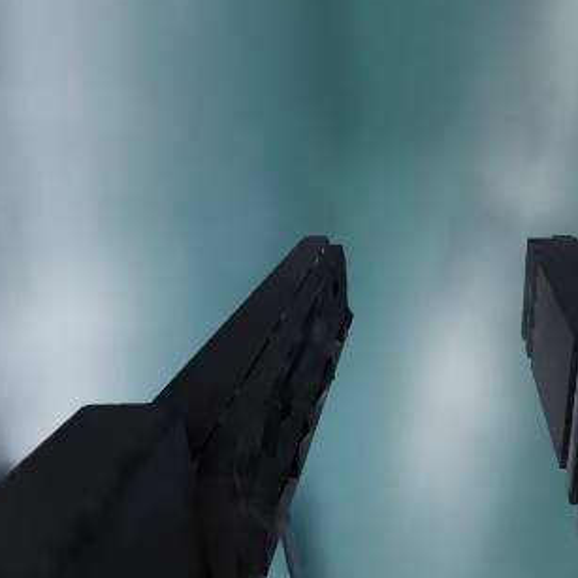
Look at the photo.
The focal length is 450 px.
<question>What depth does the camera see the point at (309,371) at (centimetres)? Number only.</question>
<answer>5.2</answer>
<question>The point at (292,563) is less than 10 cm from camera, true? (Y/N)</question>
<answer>N.</answer>
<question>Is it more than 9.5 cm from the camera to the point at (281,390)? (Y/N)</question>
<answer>N.</answer>
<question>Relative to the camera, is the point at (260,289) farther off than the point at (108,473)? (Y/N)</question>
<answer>Y.</answer>
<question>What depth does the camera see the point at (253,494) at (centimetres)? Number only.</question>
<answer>4.0</answer>
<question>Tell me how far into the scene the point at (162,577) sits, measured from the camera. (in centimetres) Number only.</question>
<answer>3.4</answer>
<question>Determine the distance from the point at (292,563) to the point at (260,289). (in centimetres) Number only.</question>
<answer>10.9</answer>
